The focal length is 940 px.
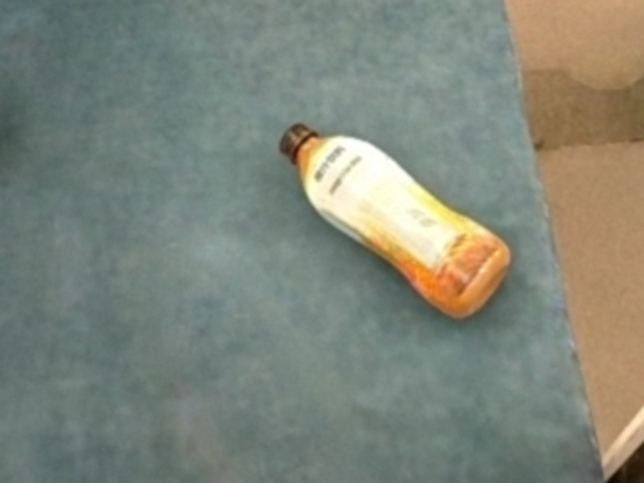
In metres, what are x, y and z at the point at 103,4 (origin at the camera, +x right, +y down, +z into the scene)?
(-0.197, -0.217, 0.875)

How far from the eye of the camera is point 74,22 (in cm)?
86.8

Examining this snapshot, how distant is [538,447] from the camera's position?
2.198ft

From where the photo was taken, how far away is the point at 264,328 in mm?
726

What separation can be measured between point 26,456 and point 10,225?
18.7 cm

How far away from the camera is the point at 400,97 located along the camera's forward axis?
2.644ft

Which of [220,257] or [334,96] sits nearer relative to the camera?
[220,257]

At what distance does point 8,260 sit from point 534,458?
1.408 ft

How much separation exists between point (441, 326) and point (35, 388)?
0.300 m

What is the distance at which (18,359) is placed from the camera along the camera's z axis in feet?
2.405

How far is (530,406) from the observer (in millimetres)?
683

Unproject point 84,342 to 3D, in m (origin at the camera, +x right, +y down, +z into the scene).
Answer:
(-0.175, 0.074, 0.735)

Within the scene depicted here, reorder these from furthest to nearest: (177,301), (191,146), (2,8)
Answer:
(2,8) > (191,146) > (177,301)

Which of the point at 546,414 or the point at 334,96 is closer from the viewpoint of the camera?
the point at 546,414

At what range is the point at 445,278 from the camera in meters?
0.669

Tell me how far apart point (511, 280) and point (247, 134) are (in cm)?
25.3

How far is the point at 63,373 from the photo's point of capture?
0.726 m
